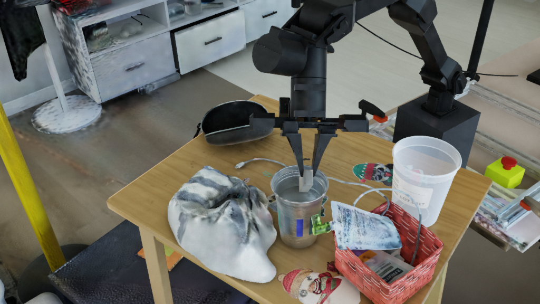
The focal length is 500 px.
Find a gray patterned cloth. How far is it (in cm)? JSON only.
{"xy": [222, 239], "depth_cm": 83.4}
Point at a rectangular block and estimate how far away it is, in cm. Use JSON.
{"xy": [308, 177], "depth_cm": 78.7}
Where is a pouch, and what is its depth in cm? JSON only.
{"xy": [354, 220], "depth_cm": 79.6}
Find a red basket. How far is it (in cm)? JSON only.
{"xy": [356, 273], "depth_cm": 78.1}
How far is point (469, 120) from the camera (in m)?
1.20
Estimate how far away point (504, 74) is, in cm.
180.7
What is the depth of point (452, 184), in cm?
100.2
